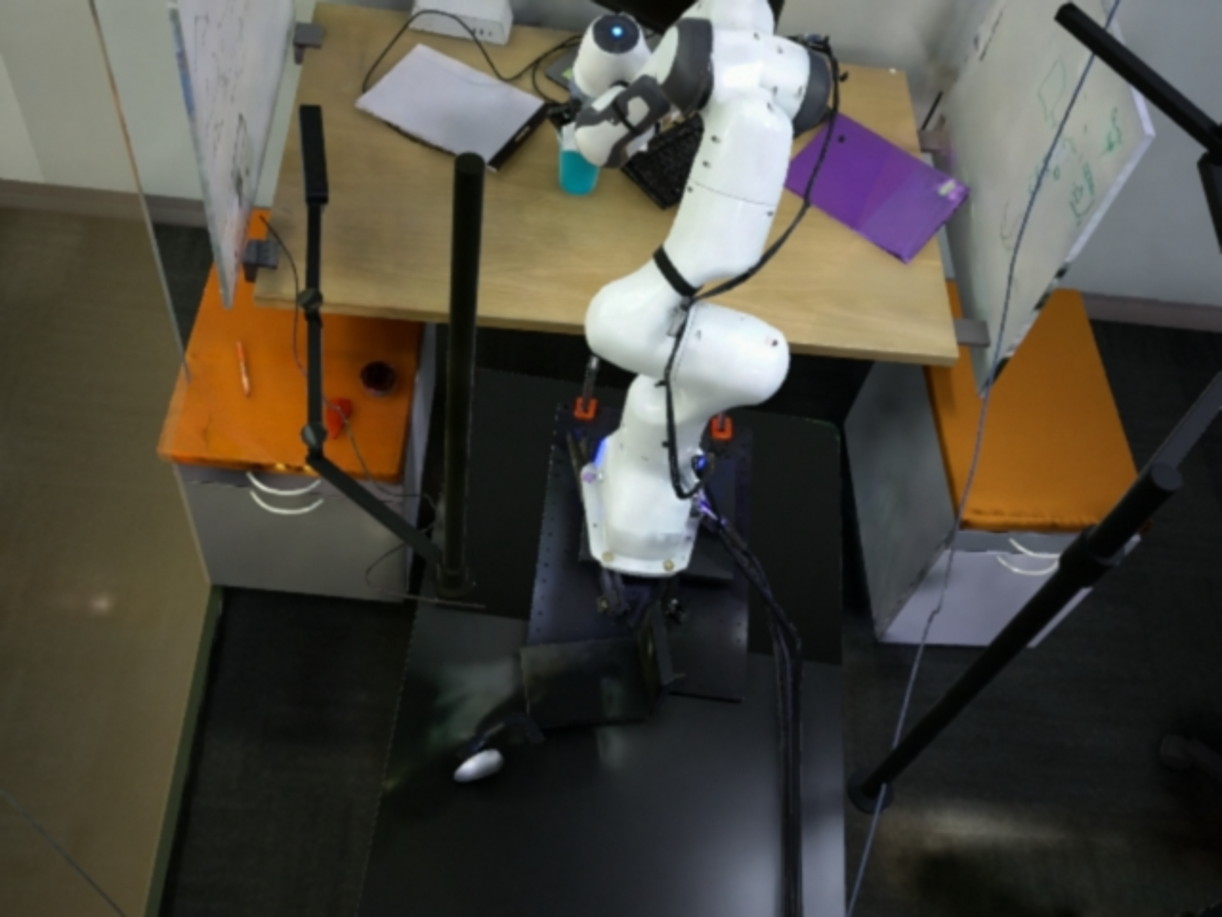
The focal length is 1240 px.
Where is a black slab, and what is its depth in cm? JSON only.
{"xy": [608, 681], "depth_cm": 165.4}
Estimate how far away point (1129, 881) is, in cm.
240.4
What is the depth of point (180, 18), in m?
1.536
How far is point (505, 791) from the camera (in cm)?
158.2
